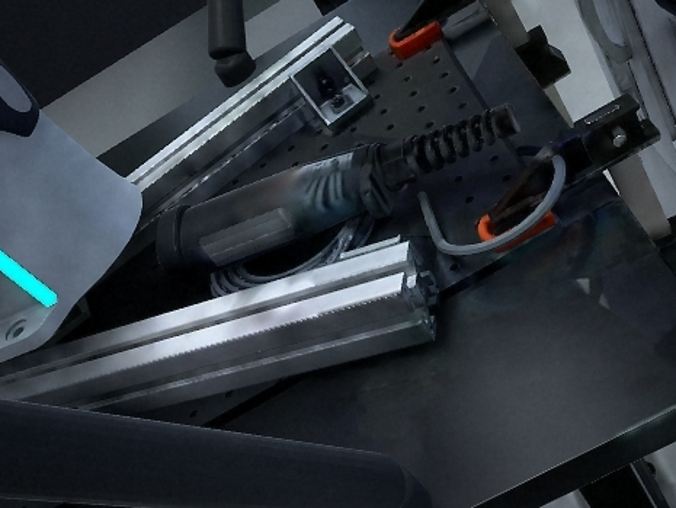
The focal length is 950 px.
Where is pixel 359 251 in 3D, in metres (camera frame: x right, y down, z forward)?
(0.012, -0.001, 0.526)

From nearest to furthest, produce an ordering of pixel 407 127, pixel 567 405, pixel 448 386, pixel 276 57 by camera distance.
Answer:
pixel 567 405 < pixel 448 386 < pixel 407 127 < pixel 276 57

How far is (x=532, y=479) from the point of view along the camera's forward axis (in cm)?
41.5

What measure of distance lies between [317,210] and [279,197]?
1.08 inches

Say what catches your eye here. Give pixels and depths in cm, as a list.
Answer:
- grey cable [557, 160]: 50.3 cm

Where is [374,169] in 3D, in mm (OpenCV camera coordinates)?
(22, -49, 565)

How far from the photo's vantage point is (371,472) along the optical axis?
0.397 meters

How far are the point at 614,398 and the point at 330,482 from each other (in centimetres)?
14.1

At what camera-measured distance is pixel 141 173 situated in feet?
2.440

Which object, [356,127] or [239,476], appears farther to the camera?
[356,127]

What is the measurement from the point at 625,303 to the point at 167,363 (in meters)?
0.260

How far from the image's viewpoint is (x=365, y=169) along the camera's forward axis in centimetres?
56.5

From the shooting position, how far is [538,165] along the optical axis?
509 millimetres

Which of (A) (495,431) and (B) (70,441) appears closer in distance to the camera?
(B) (70,441)

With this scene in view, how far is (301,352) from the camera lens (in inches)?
20.81

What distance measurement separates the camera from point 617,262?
0.482 metres

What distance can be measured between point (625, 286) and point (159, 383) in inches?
11.24

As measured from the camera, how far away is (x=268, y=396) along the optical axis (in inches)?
21.67
